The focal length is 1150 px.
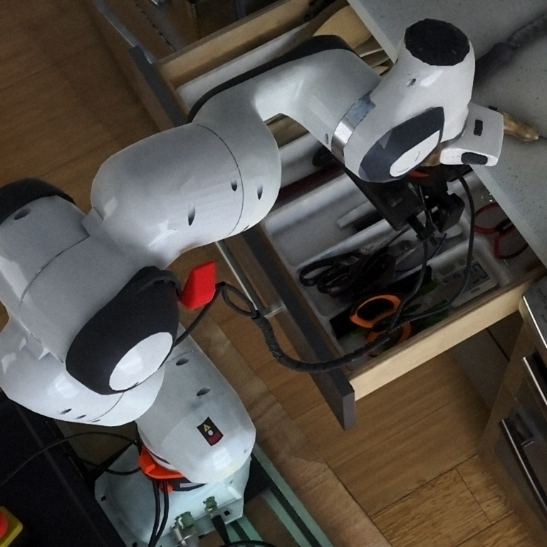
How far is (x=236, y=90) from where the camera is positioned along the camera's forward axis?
1.125 m

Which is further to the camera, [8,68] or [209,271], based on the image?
[8,68]

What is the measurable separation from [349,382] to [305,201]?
32.8cm

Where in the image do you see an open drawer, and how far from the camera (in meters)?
(495,308), 1.656 meters

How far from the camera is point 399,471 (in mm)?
2380

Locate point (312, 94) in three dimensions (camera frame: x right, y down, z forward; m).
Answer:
(0.041, -0.190, 1.216)

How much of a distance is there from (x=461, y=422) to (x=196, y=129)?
1.533 meters

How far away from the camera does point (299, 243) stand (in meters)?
1.773

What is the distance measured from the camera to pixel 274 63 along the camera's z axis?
1.196 metres

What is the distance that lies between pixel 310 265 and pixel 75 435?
17.70 inches

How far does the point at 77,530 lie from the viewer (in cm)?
145.3

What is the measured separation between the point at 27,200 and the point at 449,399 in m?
1.585

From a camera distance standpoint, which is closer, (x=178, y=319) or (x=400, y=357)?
(x=178, y=319)

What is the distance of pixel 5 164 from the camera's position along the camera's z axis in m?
2.756

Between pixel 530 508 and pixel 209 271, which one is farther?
pixel 530 508

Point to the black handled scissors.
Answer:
[362, 256]

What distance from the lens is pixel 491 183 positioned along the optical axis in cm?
163.2

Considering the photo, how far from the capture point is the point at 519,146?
1640 millimetres

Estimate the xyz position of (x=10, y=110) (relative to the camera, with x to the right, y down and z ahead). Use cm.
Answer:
(-64.6, -40.1, 281.9)
